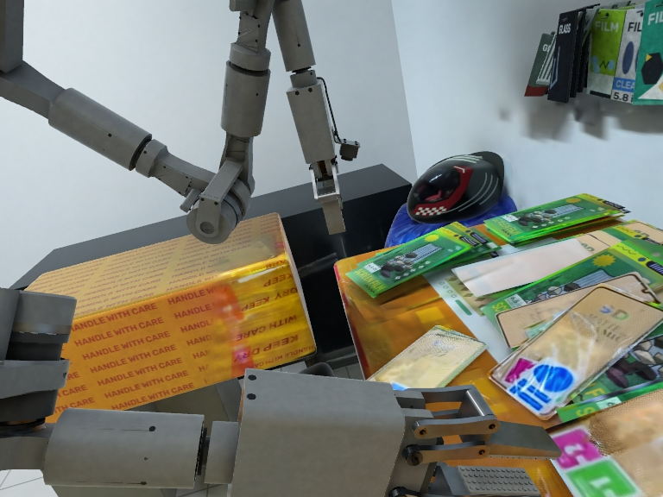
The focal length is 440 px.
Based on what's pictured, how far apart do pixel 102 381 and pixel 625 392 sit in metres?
1.345

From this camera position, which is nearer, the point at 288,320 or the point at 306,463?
the point at 306,463

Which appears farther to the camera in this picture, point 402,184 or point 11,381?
point 402,184

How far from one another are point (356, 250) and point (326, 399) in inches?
70.31

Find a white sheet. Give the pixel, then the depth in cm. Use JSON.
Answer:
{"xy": [538, 260], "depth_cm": 59.6}

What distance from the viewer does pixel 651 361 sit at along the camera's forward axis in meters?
0.391

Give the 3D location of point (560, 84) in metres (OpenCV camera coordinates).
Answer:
(0.517, -0.369, 0.992)

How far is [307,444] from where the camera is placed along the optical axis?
24.5 cm

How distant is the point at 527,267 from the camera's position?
58.8 centimetres

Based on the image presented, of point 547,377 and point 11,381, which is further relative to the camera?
point 547,377

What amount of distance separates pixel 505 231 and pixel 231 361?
94.5cm

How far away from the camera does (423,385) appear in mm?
457

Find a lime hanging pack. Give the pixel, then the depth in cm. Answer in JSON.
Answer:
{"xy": [606, 58], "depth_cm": 98.7}

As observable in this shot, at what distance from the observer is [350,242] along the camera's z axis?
201.4cm

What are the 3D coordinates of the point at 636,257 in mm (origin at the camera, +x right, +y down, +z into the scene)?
(353, 10, 509)

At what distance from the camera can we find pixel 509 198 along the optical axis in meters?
1.688

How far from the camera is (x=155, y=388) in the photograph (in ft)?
4.390

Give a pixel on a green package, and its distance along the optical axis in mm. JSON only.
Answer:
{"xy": [394, 269], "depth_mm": 657}

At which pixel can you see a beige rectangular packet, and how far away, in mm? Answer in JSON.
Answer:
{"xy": [542, 381], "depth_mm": 415}

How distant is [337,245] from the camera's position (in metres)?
2.010

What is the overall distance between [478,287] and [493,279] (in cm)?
2.5
